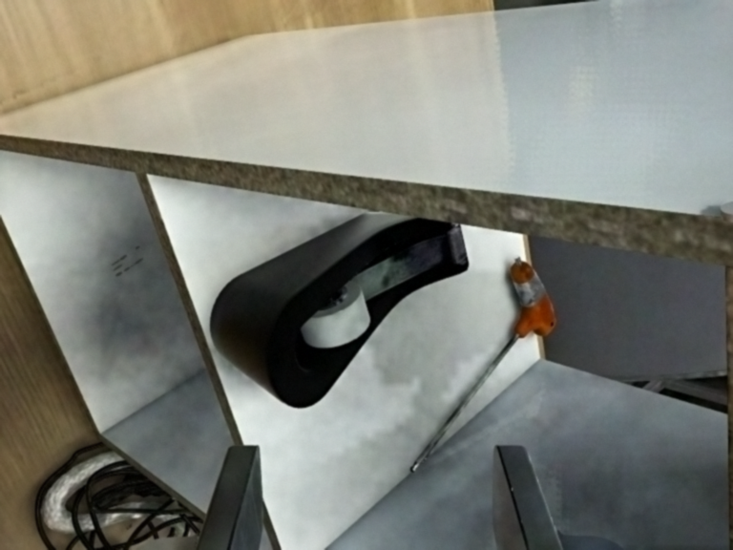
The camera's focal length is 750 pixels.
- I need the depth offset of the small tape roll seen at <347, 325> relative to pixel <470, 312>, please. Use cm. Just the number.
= -17.8
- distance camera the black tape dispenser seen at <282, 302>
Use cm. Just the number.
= 37.5
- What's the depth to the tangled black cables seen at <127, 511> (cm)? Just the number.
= 72.7
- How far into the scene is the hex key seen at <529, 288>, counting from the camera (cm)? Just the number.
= 60.4
